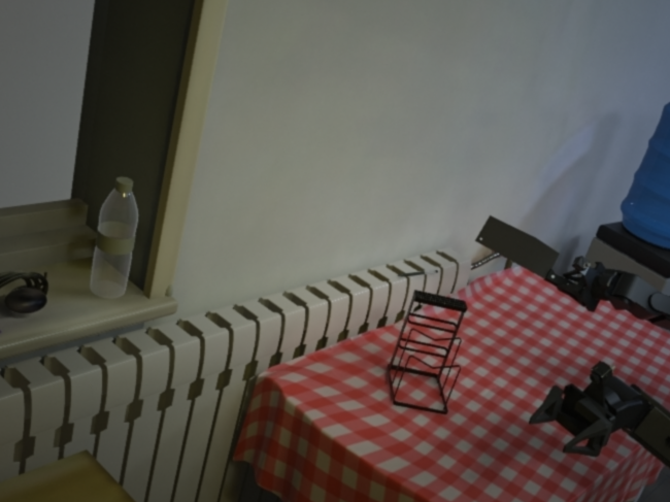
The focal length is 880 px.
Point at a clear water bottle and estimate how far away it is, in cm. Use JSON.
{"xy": [108, 235], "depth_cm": 148.9}
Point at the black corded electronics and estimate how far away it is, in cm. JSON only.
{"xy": [34, 299], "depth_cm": 141.2}
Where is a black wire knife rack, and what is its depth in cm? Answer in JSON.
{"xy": [440, 303], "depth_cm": 184.0}
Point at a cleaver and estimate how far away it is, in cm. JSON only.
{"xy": [526, 255], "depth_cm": 209.3}
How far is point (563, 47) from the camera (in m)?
2.293
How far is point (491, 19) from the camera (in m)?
1.975
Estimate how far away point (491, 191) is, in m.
2.388
